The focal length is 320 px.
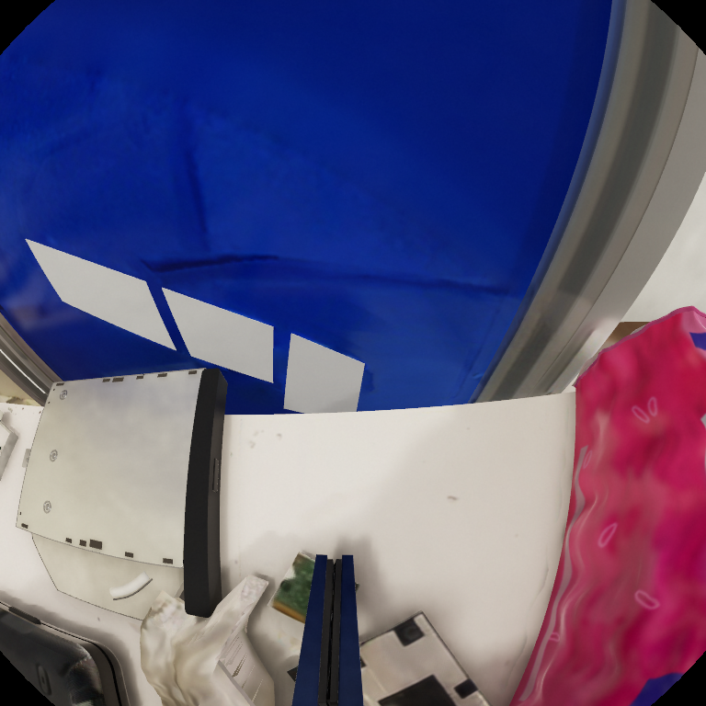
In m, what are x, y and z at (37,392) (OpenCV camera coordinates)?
(-0.307, 0.039, 0.199)

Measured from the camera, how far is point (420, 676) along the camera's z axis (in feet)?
0.244

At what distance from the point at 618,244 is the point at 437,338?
115mm

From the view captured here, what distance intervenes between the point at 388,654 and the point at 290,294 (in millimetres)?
162

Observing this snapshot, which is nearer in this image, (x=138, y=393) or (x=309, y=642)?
(x=309, y=642)

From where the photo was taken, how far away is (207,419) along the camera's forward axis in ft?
0.439

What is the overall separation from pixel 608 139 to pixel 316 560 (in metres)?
0.185

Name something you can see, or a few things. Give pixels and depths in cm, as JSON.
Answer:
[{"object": "silver optical drive", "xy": [111, 528], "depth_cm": 9.8}]

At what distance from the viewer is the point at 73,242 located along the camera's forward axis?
104mm

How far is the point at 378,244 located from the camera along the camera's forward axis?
127 mm

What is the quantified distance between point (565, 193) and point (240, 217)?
136mm

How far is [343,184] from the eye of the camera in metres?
0.104

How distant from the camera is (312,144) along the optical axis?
0.091 metres

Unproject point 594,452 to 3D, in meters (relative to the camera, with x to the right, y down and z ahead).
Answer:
(0.115, 0.047, 0.116)

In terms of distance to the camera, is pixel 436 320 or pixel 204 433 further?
pixel 436 320

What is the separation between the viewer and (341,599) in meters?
0.075

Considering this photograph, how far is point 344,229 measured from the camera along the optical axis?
120 mm

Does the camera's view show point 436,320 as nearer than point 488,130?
No
